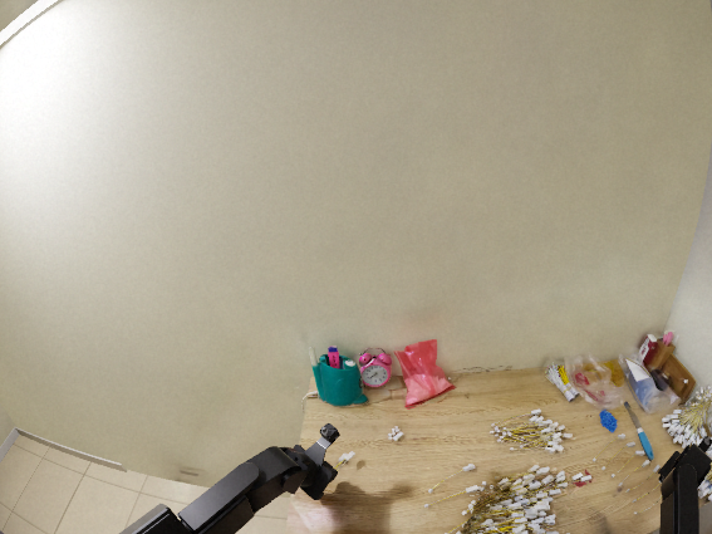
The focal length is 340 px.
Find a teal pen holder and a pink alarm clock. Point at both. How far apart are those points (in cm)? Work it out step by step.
Teal pen holder: pixel (339, 393), depth: about 84.0 cm
Pink alarm clock: pixel (374, 375), depth: about 89.8 cm
Gap across the image: about 9.7 cm
Depth gap = 89.8 - 84.0 = 5.8 cm
Total distance = sqrt(gap across the image^2 + depth gap^2) = sqrt(9.7^2 + 5.8^2) = 11.3 cm
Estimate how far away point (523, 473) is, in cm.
64.3
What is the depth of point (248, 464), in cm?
46.1
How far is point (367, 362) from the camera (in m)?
0.883
